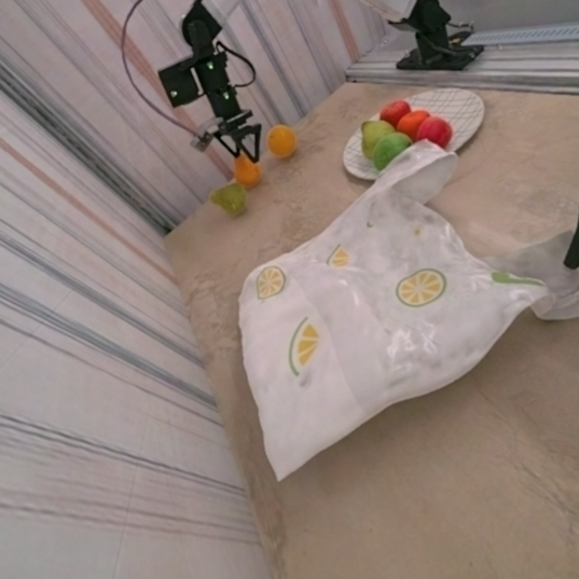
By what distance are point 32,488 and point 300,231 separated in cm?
52.2

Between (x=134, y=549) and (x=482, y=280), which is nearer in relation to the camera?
(x=134, y=549)

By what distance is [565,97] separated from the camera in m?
0.503

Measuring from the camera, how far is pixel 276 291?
45.7 cm

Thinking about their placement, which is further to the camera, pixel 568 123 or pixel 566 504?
pixel 568 123

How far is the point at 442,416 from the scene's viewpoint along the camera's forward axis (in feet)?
1.176

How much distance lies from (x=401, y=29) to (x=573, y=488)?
836 millimetres

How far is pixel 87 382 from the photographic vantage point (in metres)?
0.313

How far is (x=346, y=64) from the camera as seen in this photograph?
0.963 metres

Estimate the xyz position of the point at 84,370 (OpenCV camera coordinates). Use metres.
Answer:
(-0.198, 0.075, 0.319)

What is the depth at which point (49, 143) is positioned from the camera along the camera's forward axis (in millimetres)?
671

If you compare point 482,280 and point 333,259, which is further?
point 333,259

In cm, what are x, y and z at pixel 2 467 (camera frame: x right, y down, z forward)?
(-17.6, 10.7, 20.5)

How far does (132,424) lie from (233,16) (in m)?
0.937

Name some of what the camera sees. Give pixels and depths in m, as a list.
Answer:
- green pear (223, 196): 0.747 m
- white plastic bag (390, 265): 0.448 m
- yellow-orange round fruit (285, 136): 0.785 m

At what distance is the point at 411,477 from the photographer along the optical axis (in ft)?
1.130

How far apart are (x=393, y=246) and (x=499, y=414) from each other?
22.2 cm

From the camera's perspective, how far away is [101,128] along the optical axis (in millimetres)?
782
